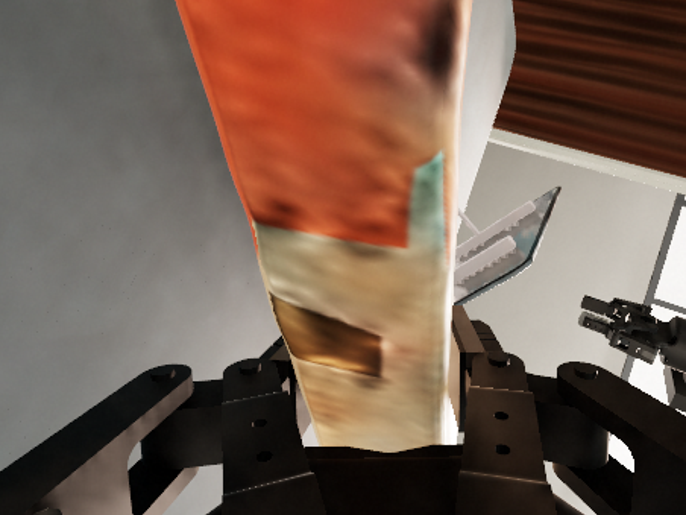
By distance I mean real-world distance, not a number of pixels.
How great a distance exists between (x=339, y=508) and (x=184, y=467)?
53 mm

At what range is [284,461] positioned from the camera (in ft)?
0.246

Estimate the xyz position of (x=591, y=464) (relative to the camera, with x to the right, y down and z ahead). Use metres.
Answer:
(0.054, 0.044, 0.102)

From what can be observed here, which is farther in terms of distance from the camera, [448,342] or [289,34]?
[448,342]

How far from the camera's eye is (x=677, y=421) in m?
0.085

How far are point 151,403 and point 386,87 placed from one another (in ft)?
0.264

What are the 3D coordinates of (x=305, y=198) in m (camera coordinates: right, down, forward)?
(-0.006, -0.010, 0.076)

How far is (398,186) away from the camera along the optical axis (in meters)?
0.071

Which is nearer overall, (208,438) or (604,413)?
(604,413)

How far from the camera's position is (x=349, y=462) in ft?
0.272

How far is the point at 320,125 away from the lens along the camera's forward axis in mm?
65

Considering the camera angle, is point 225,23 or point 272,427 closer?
point 225,23

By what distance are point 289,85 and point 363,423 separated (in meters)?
0.093

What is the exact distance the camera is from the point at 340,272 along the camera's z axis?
87 millimetres

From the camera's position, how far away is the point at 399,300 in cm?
8.9

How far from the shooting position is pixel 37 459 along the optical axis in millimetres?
88
